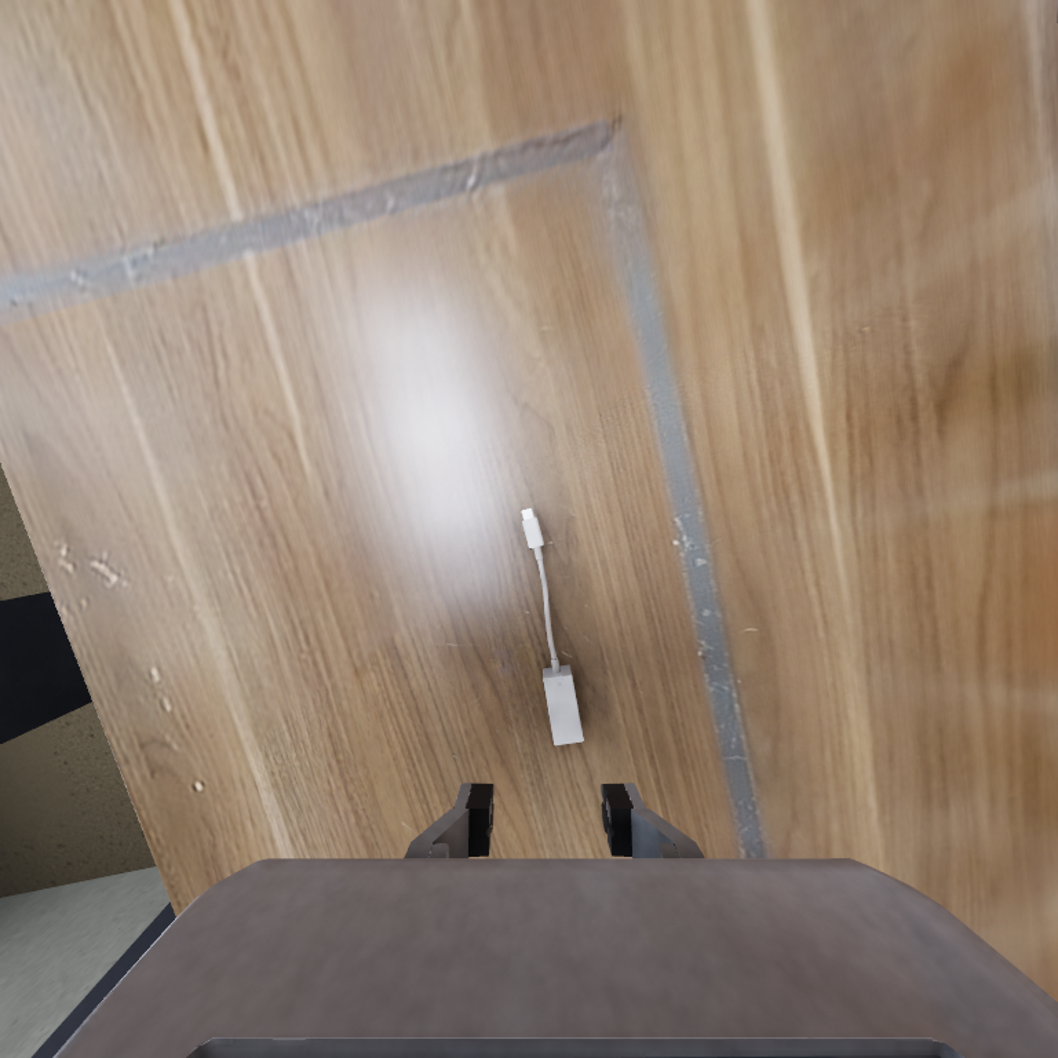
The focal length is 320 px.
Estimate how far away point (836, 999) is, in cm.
6.6
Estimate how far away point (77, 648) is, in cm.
23.3
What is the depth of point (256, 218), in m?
0.205
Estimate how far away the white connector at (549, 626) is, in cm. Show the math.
True span ≈ 16.5 cm
Opposite edges: (529, 508), (569, 743)
Apparent span = √((569 − 529)² + (743 − 508)²) = 238 px
Distance = focal length × true span / apparent span = 320 × 16.5 / 238 = 22.2 cm
